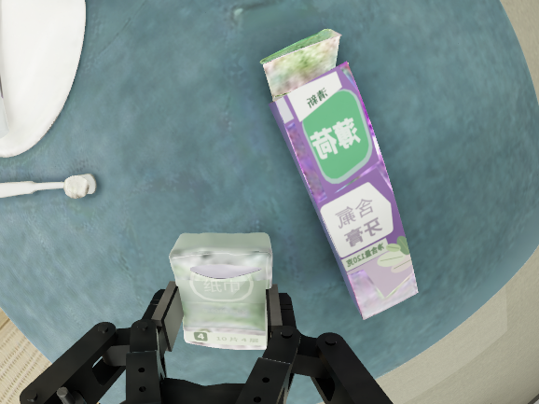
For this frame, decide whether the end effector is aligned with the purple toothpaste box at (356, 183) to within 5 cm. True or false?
False

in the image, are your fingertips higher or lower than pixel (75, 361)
Higher

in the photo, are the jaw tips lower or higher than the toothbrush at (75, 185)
Lower

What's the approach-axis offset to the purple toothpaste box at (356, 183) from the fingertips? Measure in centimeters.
4.1 cm

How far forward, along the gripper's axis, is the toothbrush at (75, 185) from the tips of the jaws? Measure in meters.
0.061 m

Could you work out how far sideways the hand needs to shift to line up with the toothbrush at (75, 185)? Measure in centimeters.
Left 12.7 cm

